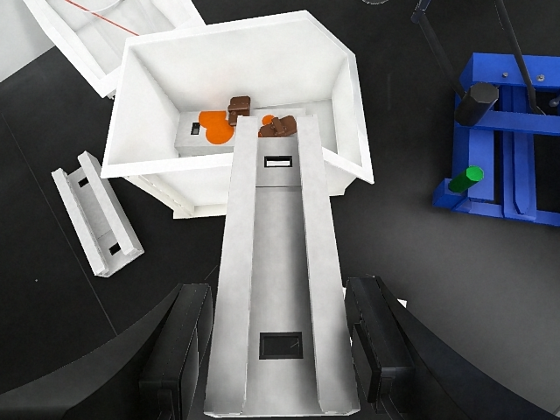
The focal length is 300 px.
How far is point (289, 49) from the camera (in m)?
0.30
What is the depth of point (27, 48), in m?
0.45
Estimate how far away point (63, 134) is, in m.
0.41
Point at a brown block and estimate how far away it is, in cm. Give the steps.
Location: (234, 107)
Opposite edges: (228, 111), (250, 110)
Size in the image = √((250 − 228)² + (111 − 110)²) = 22 px
Physical size ≈ 2.5 cm
Distance from the camera = focal length × physical size ÷ size in the image = 300 × 2.5 ÷ 22 = 34.1 cm
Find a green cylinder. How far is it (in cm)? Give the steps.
Location: (471, 178)
Opposite edges: (452, 190), (480, 168)
Size in the image = √((480 − 452)² + (190 − 168)²) = 36 px
Physical size ≈ 3.0 cm
Distance from the camera = focal length × physical size ÷ size in the image = 300 × 3.0 ÷ 36 = 25.0 cm
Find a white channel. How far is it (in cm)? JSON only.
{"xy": [272, 212], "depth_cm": 15.9}
